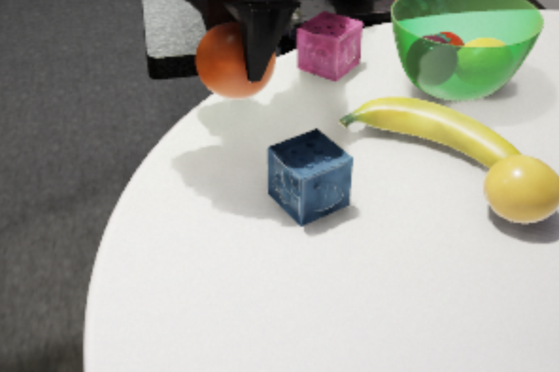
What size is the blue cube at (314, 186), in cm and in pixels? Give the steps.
Real size ≈ 7.4 cm
Edges: (294, 136), (326, 214)
Size in the image = √((326 - 294)² + (214 - 136)²) = 84 px
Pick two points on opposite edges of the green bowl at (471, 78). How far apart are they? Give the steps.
Real size ≈ 13.1 cm
Edges: (396, 43), (534, 43)
Size in the image = 534 - 396 = 138 px
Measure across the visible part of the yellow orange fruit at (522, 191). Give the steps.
Real size ≈ 5.5 cm
Edges: (522, 155), (522, 222)
Size in the image = 222 - 155 = 67 px
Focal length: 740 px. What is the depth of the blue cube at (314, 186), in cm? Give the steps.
Depth = focal length × real size / size in the image = 740 × 7.4 / 84 = 65.2 cm
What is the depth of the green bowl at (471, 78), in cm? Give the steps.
Depth = focal length × real size / size in the image = 740 × 13.1 / 138 = 70.2 cm
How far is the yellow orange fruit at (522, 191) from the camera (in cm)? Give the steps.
Depth = focal length × real size / size in the image = 740 × 5.5 / 67 = 60.7 cm
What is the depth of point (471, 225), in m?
0.631
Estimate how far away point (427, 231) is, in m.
0.628
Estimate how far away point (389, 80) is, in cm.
83.0
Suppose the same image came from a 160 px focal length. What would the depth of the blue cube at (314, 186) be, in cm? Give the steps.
Depth = focal length × real size / size in the image = 160 × 7.4 / 84 = 14.1 cm
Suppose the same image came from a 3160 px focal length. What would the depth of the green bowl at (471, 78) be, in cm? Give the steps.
Depth = focal length × real size / size in the image = 3160 × 13.1 / 138 = 300.0 cm
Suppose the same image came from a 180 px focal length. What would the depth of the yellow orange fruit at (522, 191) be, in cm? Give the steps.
Depth = focal length × real size / size in the image = 180 × 5.5 / 67 = 14.8 cm
